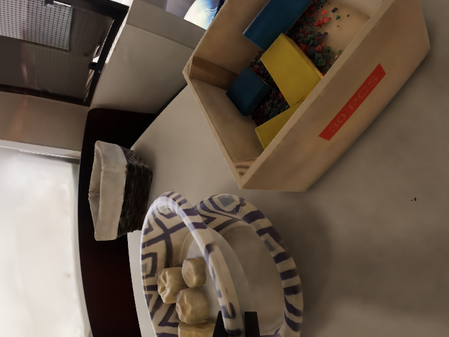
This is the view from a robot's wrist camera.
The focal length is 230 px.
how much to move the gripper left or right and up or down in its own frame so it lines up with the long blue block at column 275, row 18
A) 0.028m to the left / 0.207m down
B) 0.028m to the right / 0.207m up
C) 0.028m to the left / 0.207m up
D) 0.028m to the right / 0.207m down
B)
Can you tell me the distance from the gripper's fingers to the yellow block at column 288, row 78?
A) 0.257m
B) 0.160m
B)
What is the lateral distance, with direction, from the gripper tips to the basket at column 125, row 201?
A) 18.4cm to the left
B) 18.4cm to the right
A)
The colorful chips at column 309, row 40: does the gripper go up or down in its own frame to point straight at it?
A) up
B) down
A)
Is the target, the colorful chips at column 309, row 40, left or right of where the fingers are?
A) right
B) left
A)
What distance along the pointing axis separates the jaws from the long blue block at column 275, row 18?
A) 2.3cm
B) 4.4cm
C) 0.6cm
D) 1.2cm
A)
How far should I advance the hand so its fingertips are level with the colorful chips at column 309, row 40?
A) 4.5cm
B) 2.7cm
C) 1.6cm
B)
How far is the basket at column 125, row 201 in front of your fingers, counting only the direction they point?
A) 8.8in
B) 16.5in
A)
